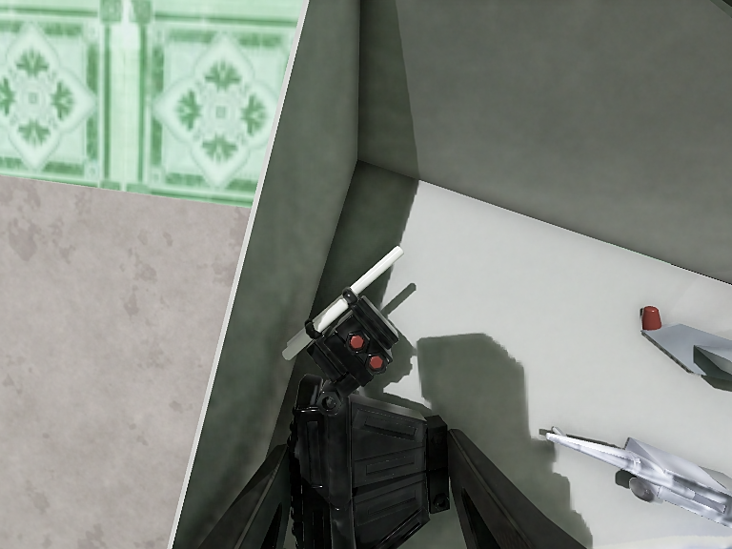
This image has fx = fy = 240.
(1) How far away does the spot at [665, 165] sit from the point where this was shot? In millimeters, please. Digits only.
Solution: 67
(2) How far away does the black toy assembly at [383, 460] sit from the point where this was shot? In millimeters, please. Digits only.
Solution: 78
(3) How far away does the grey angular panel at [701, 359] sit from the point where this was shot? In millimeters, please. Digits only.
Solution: 95
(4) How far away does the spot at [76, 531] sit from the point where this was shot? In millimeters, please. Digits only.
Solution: 134
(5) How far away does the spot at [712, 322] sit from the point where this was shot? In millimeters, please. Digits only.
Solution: 98
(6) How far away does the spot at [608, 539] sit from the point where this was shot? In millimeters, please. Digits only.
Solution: 109
